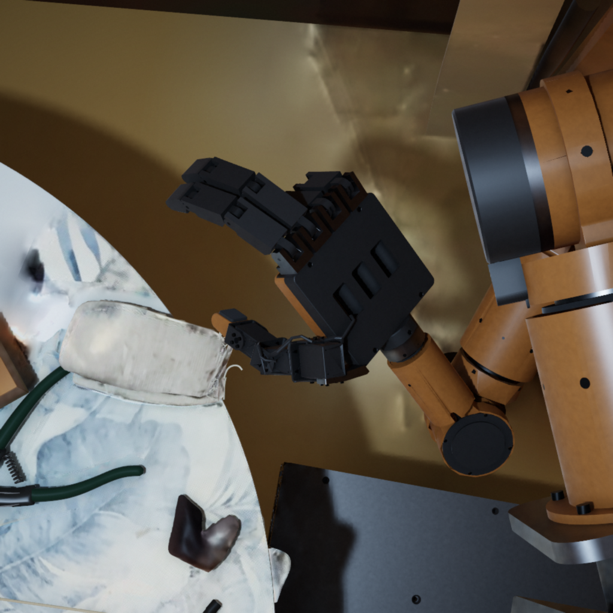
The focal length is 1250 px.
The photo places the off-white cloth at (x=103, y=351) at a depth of 1.33 m.
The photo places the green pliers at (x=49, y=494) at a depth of 1.31 m.
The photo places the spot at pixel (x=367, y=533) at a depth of 1.72 m.
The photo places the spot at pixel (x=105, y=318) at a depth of 1.34 m.
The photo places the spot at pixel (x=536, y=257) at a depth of 1.24 m.
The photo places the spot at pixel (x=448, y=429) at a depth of 1.27 m.
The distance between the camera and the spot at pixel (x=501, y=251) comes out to 0.93 m.
